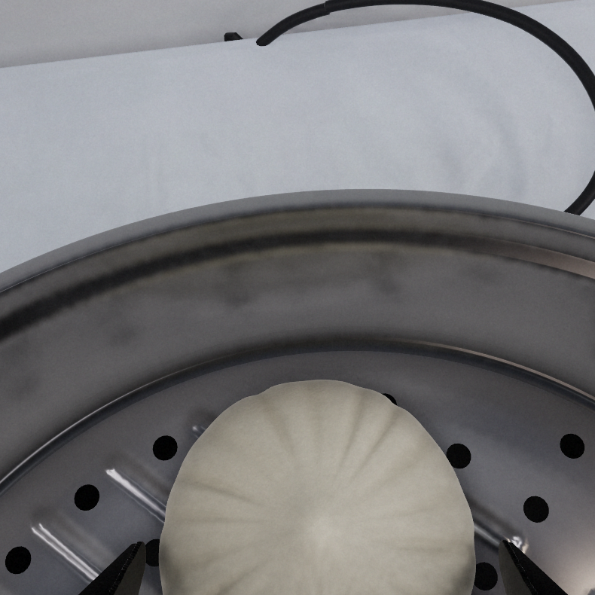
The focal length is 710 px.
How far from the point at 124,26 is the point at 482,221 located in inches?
13.34

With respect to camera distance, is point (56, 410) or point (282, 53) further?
point (282, 53)

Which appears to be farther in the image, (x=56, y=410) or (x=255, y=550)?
(x=56, y=410)

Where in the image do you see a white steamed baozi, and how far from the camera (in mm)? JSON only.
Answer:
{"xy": [365, 575], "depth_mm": 143}

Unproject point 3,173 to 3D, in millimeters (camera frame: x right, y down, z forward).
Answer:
(-160, -68, 393)

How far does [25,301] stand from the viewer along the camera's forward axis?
14.3 centimetres

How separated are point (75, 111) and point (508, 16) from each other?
0.780 ft

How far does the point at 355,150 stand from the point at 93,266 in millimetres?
270

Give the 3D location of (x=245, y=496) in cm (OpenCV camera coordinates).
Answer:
(-1.1, 4.2, 15.2)

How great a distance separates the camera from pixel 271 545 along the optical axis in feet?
0.471

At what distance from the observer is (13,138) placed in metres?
0.400

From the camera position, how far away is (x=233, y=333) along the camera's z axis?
19.6 cm

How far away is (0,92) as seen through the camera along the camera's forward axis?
0.410 meters

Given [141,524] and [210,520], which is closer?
[210,520]

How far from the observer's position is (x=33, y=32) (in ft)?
1.352

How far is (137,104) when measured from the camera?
40.5 cm

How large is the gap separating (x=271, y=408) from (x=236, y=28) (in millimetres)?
323

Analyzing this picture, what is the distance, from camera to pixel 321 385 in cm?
17.5
